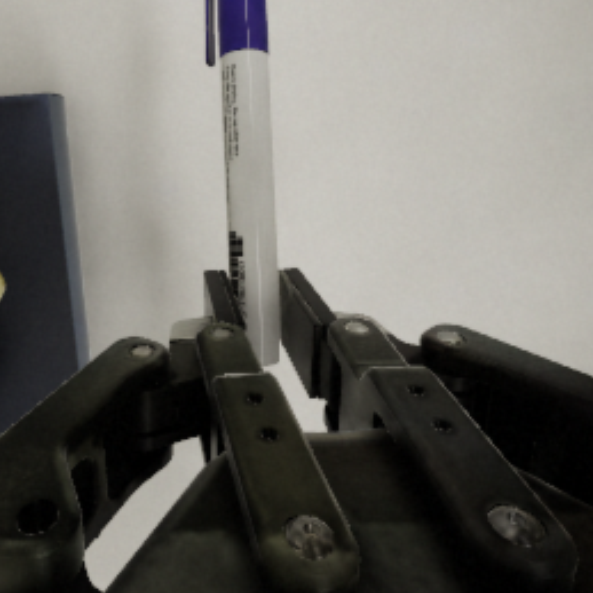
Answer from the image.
Q: Say the depth of the point at (175, 278). Give it in centimetres. A rough figure will do.
A: 30
Q: How much distance separates the camera from the white marker near (250, 193)? Give it in centimetres. A rough figure will do.
A: 15
Q: How far are the point at (530, 83) and the point at (101, 548) from each other? Give it in centimetres. A rough figure will do.
A: 38
Q: What depth would a depth sensor at the camera report for the point at (530, 83)? Give it in centimetres. A rough figure will do.
A: 32
Q: Can you tell how far the point at (101, 548) is from the camera? Give it in centimetres. A rough figure will do.
A: 35
Q: Which is nearer in depth, the point at (390, 8) or the point at (573, 516)?
A: point at (573, 516)
Q: Which is further off, the point at (399, 502) or the point at (147, 392)?
A: point at (147, 392)
Q: How far is the point at (399, 502) away from the white marker near (250, 193)? Give it in centimetres. A rough figure will do.
A: 9
